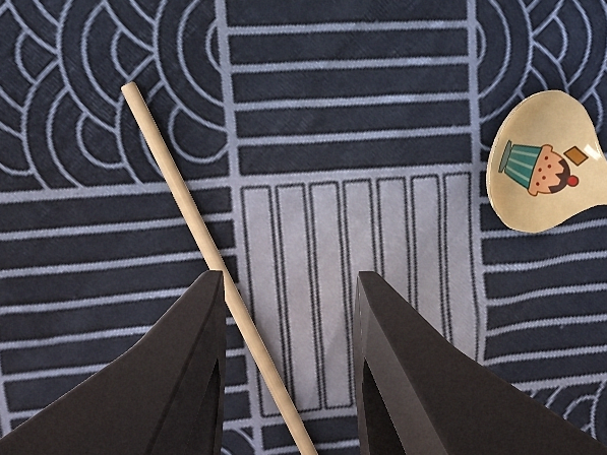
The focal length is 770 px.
1. In this picture, how far from the camera is the spot at pixel x=169, y=193, in cm? Round it. Return JSON.
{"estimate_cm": 22}
2. Compute the depth of the cream spoon at x=552, y=172 in camera coordinates. Use cm. Round it. Return JSON.
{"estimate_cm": 25}
3. Guess how far the wooden chopstick at x=244, y=316 is from the lens. Use cm. Round it. Return JSON.
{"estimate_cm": 23}
4. Next, the distance between the spot at pixel x=503, y=178 and the wooden chopstick at x=244, y=316. Use cm. Round it. Return JSON.
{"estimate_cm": 9}
